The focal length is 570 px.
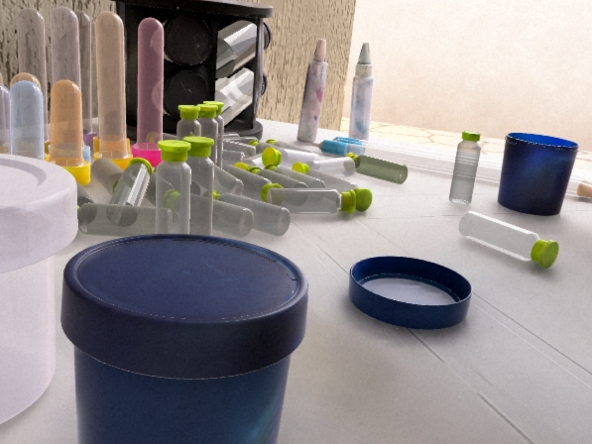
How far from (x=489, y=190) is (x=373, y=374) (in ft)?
1.17

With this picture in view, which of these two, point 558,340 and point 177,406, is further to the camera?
point 558,340

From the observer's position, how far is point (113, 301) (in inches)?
4.77

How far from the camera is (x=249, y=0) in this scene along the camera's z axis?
1035 mm

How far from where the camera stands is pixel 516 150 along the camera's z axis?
459mm

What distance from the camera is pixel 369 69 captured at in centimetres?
67.2

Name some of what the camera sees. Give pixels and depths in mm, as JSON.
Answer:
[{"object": "tall tube", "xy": [145, 84], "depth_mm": 486}, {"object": "spice jar", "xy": [193, 38], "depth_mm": 558}, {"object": "vial", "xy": [331, 200], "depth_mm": 405}]

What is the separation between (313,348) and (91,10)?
0.64 m

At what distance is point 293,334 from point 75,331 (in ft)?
0.16

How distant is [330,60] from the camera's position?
1427 mm

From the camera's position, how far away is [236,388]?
126 mm

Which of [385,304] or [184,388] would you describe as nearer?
[184,388]

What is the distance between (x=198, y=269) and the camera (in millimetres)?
145

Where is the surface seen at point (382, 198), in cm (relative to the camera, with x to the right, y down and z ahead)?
(7.2, -1.9, 47.2)

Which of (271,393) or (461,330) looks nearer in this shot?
(271,393)

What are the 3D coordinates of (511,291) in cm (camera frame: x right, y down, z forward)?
(11.8, 3.8, 31.1)

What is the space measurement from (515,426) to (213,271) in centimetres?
12.6

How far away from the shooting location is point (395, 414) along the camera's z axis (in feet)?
0.65
